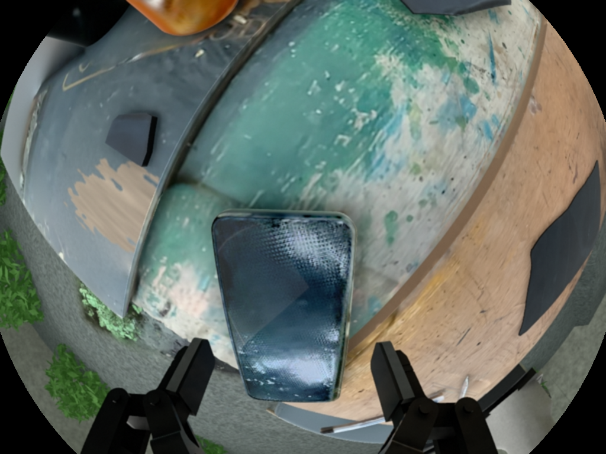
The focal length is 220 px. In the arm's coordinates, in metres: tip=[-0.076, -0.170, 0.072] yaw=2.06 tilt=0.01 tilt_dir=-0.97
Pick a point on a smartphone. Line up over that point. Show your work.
Smartphone: at (280, 278)
Going straight down, the gripper lands at: (293, 324)
Error right in the image ~ -0.006 m
Error up in the image ~ 0.031 m
Image right, in the arm's axes = (cos(yaw), sin(yaw)) = (cos(2.06), sin(2.06)) = (-0.470, 0.883)
Image up, in the arm's axes = (-sin(yaw), cos(yaw)) = (-0.883, -0.470)
Move = error right * image right + error up * image up = -0.006 * (-0.470, 0.883) + 0.031 * (-0.883, -0.470) = (-0.025, -0.020) m
Goal = tip + move = (-0.076, -0.170) + (-0.025, -0.020) = (-0.101, -0.190) m
Distance to move = sqrt((-0.025)**2 + (-0.020)**2) = 0.032 m
Lined up before the move (within 0.02 m)? 0.032 >= 0.02, so no
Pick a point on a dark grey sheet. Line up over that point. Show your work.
Dark grey sheet: at (548, 247)
Going straight down, the gripper lands at: (293, 324)
Error right in the image ~ 0.240 m
Error up in the image ~ 0.041 m
Image right, in the arm's axes = (cos(yaw), sin(yaw)) = (cos(2.06), sin(2.06)) = (-0.470, 0.883)
Image up, in the arm's axes = (-sin(yaw), cos(yaw)) = (-0.883, -0.470)
Move = error right * image right + error up * image up = 0.240 * (-0.470, 0.883) + 0.041 * (-0.883, -0.470) = (-0.149, 0.193) m
Goal = tip + move = (-0.076, -0.170) + (-0.149, 0.193) = (-0.225, 0.023) m
Distance to move = sqrt((-0.149)**2 + 0.193**2) = 0.244 m
Lined up before the move (within 0.02 m)? 0.244 >= 0.02, so no
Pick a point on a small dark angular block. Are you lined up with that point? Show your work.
Small dark angular block: at (122, 135)
Going straight down, the gripper lands at: (293, 324)
Error right in the image ~ -0.099 m
Error up in the image ~ 0.115 m
Image right, in the arm's axes = (cos(yaw), sin(yaw)) = (cos(2.06), sin(2.06)) = (-0.470, 0.883)
Image up, in the arm's axes = (-sin(yaw), cos(yaw)) = (-0.883, -0.470)
Move = error right * image right + error up * image up = -0.099 * (-0.470, 0.883) + 0.115 * (-0.883, -0.470) = (-0.055, -0.141) m
Goal = tip + move = (-0.076, -0.170) + (-0.055, -0.141) = (-0.131, -0.311) m
Distance to move = sqrt((-0.055)**2 + (-0.141)**2) = 0.151 m
Lined up (within 0.02 m)? 0.151 >= 0.02, so no
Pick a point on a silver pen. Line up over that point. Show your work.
Silver pen: at (332, 429)
Going straight down, the gripper lands at: (293, 324)
Error right in the image ~ 0.040 m
Error up in the image ~ -0.186 m
Image right, in the arm's axes = (cos(yaw), sin(yaw)) = (cos(2.06), sin(2.06)) = (-0.470, 0.883)
Image up, in the arm's axes = (-sin(yaw), cos(yaw)) = (-0.883, -0.470)
Move = error right * image right + error up * image up = 0.040 * (-0.470, 0.883) + (-0.186) * (-0.883, -0.470) = (0.145, 0.123) m
Goal = tip + move = (-0.076, -0.170) + (0.145, 0.123) = (0.069, -0.047) m
Distance to move = sqrt(0.145**2 + 0.123**2) = 0.190 m
Lined up before the move (within 0.02 m)? 0.190 >= 0.02, so no
